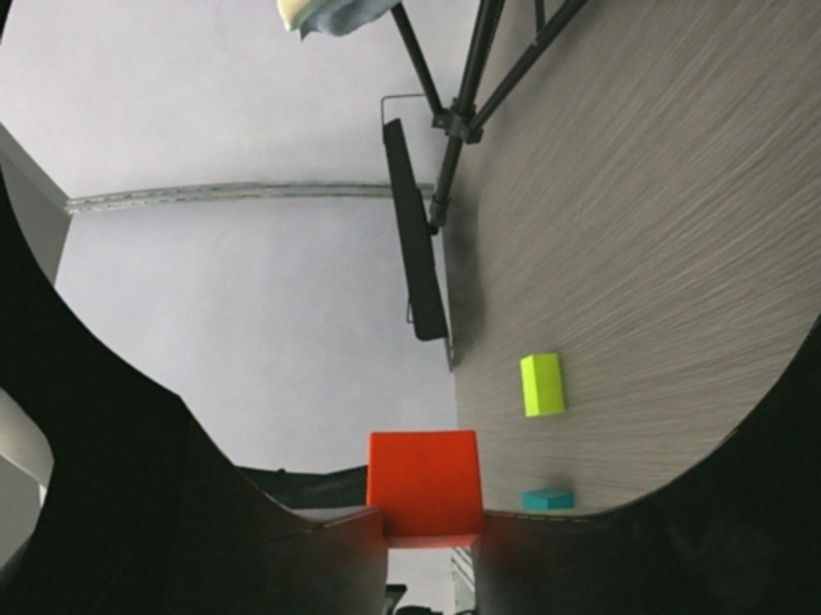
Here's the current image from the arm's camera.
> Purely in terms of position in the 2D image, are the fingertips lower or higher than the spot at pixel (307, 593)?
The fingertips are higher in the 2D image.
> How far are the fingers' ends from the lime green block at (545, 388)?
About 24.5 centimetres straight-line.
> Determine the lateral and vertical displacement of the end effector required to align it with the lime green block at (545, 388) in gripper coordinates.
It's 10.8 centimetres to the right and 6.9 centimetres down in the gripper's frame.
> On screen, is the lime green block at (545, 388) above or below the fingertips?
In the image, the lime green block at (545, 388) is above the fingertips.
